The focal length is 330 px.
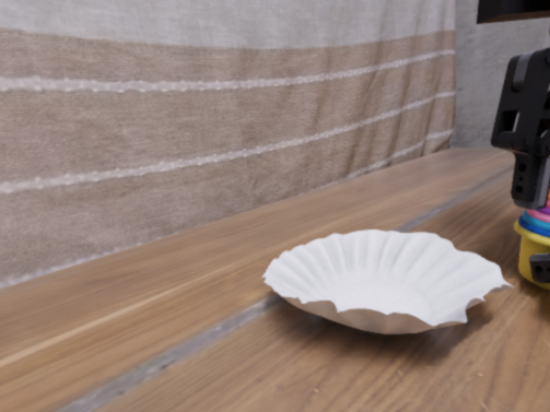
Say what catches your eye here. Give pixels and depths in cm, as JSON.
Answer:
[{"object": "light blue cup", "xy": [534, 222], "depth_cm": 25.8}, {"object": "white coffee filter", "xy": [396, 286], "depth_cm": 28.1}]

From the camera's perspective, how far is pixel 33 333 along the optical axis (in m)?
0.27

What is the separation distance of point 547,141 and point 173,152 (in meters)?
0.44

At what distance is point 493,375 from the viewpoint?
0.18m

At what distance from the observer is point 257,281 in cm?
32.4

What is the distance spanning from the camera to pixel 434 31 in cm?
93.8

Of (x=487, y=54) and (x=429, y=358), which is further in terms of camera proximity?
(x=487, y=54)

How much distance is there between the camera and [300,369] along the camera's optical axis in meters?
0.20

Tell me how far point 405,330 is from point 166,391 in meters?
0.16

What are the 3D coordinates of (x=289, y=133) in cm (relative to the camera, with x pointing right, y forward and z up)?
(2.8, 65.8, 13.3)

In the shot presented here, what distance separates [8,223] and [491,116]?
1.16m

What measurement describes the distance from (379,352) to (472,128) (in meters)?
1.05

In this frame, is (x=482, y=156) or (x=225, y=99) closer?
(x=225, y=99)

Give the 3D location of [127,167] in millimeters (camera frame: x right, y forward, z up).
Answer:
(-205, 470, 49)

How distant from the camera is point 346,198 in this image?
1.985 feet

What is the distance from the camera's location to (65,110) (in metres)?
0.42

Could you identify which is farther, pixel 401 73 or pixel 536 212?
pixel 401 73

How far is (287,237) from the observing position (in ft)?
1.44
